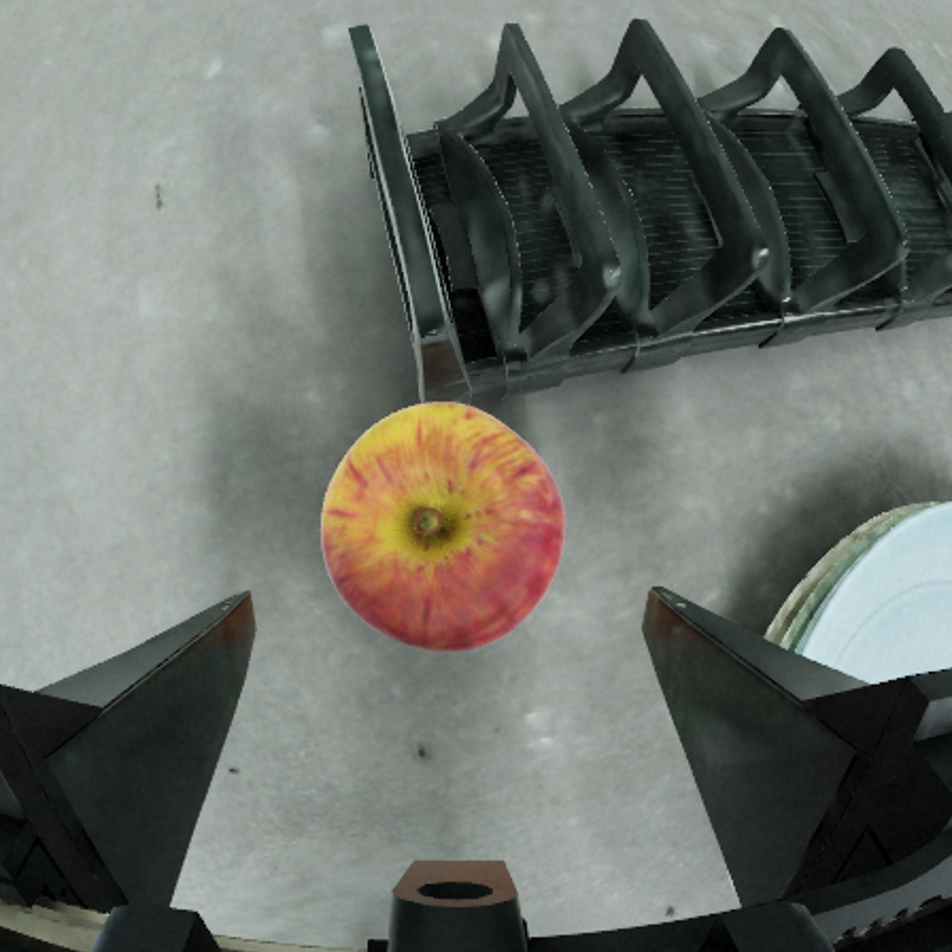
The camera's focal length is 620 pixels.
Q1. Tell me the width of the red apple at (481,532) in the real world. Round it.
A1. 6 centimeters

Q2. Find the distance between the red apple at (481,532) and the black plate rack at (540,277). Round it.
A2. 11 centimeters

Q3. Along the viewing direction, how far away is the red apple at (481,532)? Round it.
A3. 15 centimeters

